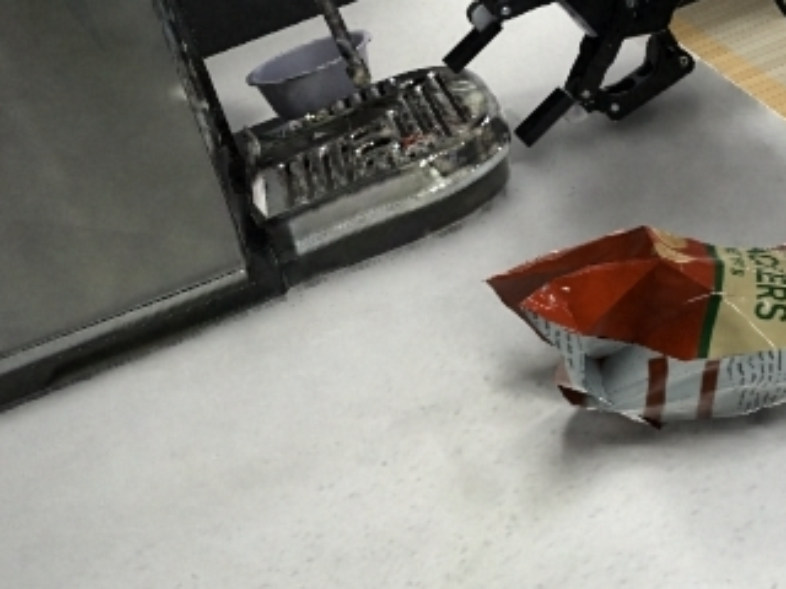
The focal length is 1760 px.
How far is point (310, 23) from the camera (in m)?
1.549
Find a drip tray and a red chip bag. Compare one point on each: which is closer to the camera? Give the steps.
Drip tray: pixel (325, 219), depth ~ 91.1 cm
Red chip bag: pixel (681, 322), depth ~ 62.4 cm
Compare the depths: 62.4 < 91.1
Closer: red chip bag
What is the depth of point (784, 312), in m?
0.615
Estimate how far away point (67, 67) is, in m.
0.870
